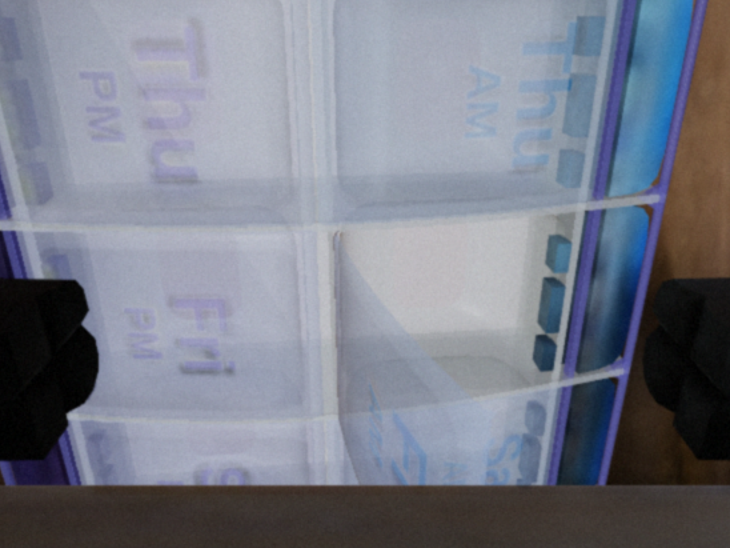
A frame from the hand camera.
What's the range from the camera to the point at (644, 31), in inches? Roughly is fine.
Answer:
3 inches
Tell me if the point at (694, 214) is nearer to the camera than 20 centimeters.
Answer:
Yes
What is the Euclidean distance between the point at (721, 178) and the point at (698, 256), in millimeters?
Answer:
16 millimeters
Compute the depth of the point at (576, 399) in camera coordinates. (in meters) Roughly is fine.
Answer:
0.11 meters
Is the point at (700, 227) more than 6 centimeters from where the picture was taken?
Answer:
Yes
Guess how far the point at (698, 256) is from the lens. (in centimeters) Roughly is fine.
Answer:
12 centimeters
